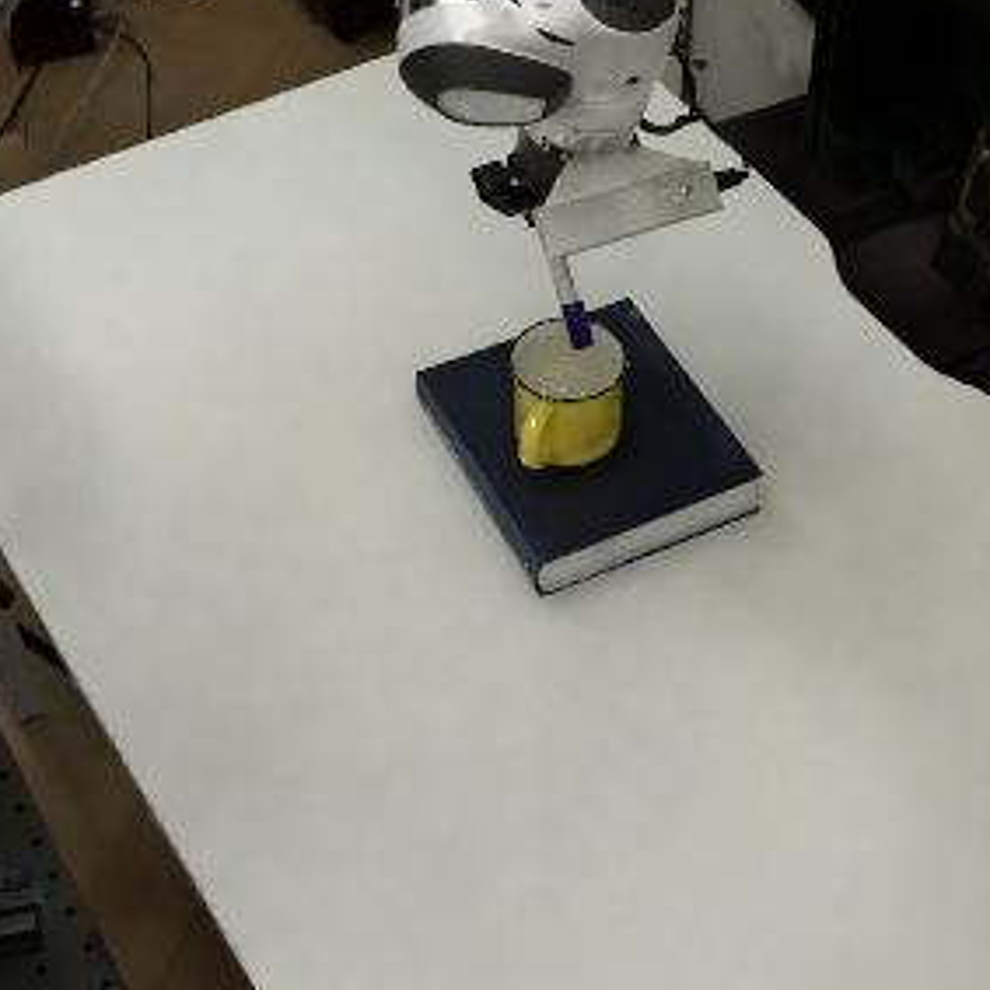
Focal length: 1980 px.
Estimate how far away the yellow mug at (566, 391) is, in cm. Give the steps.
Physical size ≈ 8.7 cm
Opposite edges: (514, 395), (622, 387)
Size in the image = sqrt((622 - 514)^2 + (395 - 387)^2) = 108 px
Depth = focal length * physical size / size in the image = 1980 * 8.7 / 108 = 159.5 cm
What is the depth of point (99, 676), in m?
1.52
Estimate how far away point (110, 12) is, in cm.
327.1
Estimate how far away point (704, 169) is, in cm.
140.7
